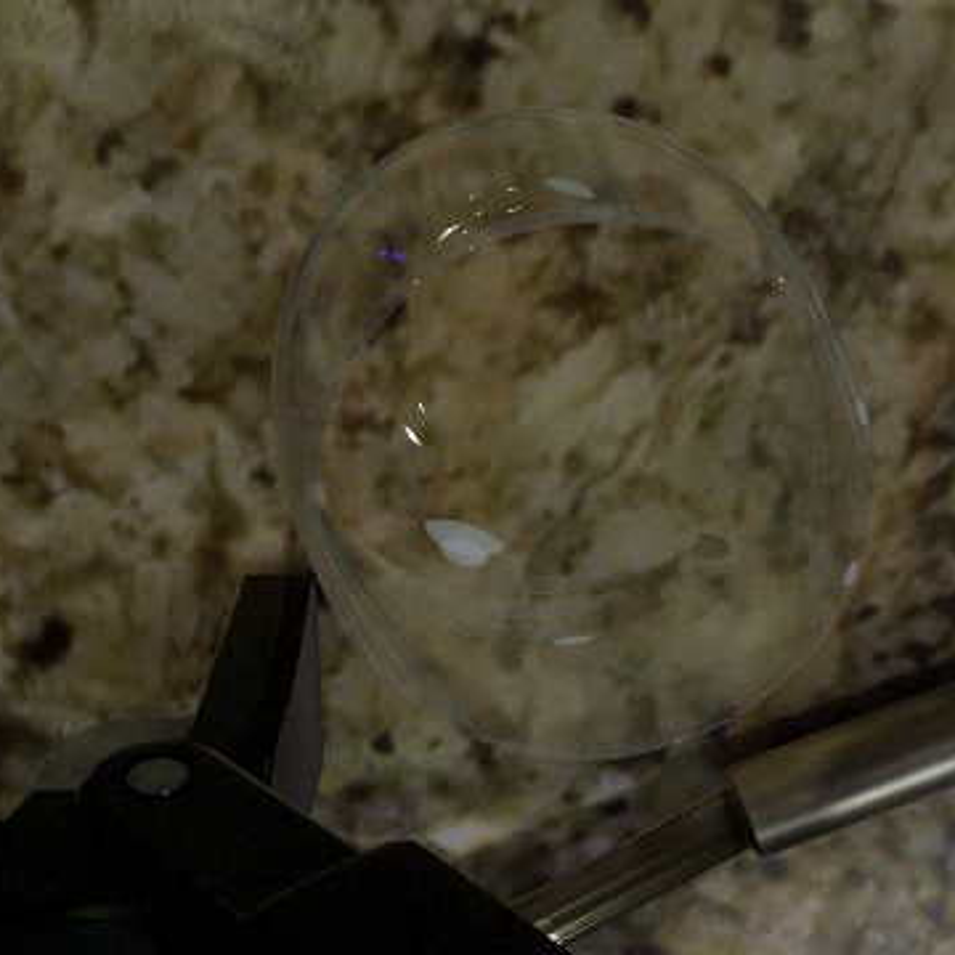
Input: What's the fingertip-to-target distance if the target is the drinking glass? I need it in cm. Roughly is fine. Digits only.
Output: 11
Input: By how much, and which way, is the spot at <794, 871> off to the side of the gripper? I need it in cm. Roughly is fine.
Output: right 4
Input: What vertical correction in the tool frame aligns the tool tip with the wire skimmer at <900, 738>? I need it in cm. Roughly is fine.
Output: down 7
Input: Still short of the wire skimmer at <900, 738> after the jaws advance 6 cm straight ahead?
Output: Yep
